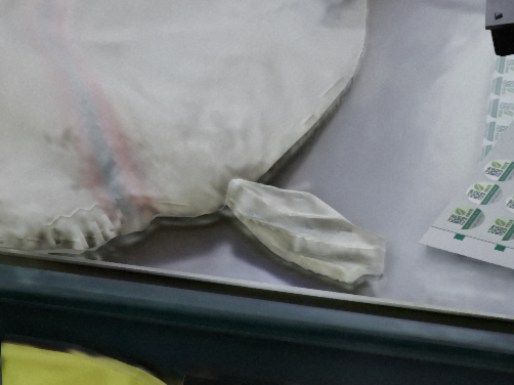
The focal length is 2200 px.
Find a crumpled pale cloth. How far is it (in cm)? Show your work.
Position in the image: (336, 243)
Edges: (228, 184), (379, 275)
Size in pixels = √((379 - 228)² + (275 - 184)²) = 176 px
Real size ≈ 8.5 cm
Depth = focal length × real size / size in pixels = 2200 × 8.5 / 176 = 106.2 cm
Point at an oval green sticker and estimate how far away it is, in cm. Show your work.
Position in the image: (486, 198)
Edges: (466, 193), (502, 193)
Size in pixels = 502 - 466 = 36 px
Real size ≈ 1.9 cm
Depth = focal length × real size / size in pixels = 2200 × 1.9 / 36 = 116.1 cm
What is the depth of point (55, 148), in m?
1.05
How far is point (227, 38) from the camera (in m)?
1.25
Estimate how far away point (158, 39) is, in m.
1.24
